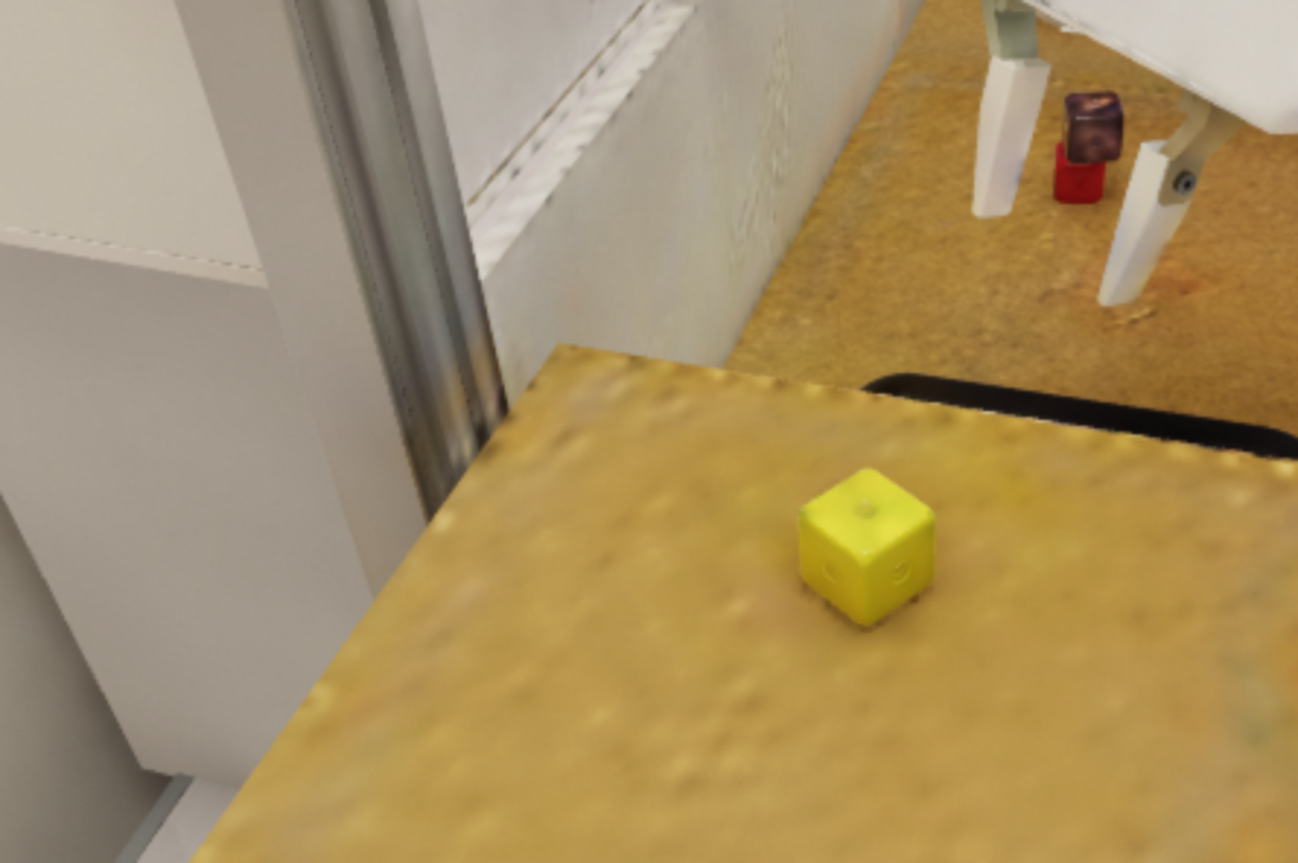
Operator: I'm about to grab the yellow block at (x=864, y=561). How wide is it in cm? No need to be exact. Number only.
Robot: 5
